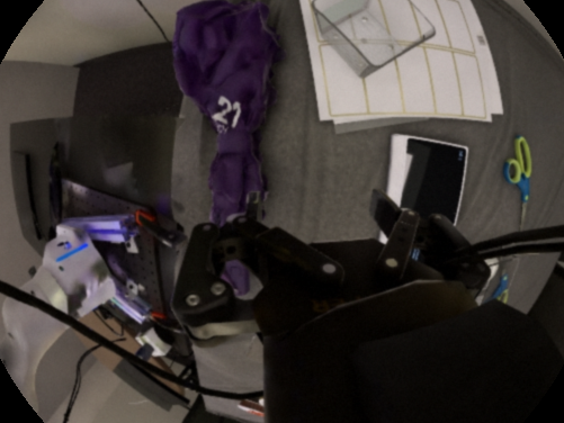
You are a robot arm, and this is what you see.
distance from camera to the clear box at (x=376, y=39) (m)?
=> Approximately 0.205 metres.
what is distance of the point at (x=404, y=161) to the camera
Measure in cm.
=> Depth: 24.5 centimetres.
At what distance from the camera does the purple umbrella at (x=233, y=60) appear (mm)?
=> I'd estimate 189 millimetres.
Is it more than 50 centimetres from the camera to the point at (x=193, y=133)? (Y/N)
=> N
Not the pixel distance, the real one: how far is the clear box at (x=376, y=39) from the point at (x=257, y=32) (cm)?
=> It comes to 15.2 centimetres.
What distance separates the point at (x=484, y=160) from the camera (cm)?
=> Maybe 23.2 centimetres.
